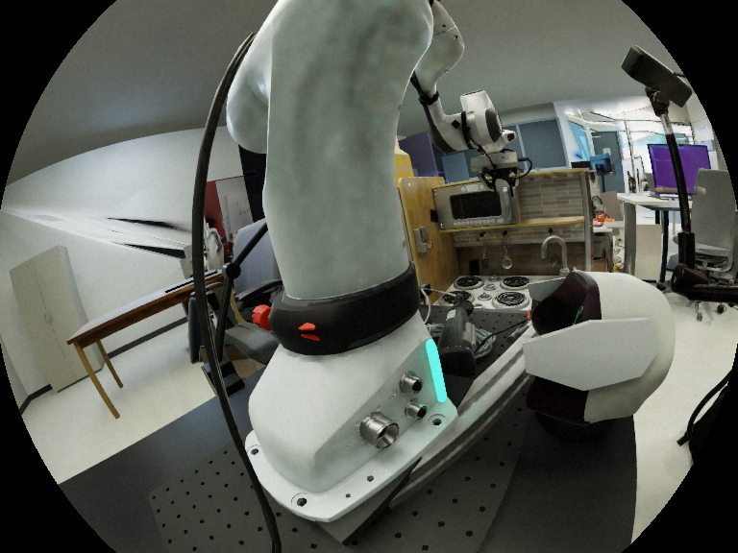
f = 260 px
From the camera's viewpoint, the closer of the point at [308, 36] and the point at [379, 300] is the point at [308, 36].
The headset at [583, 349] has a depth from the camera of 11 centimeters.
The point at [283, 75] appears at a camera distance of 11 centimeters.
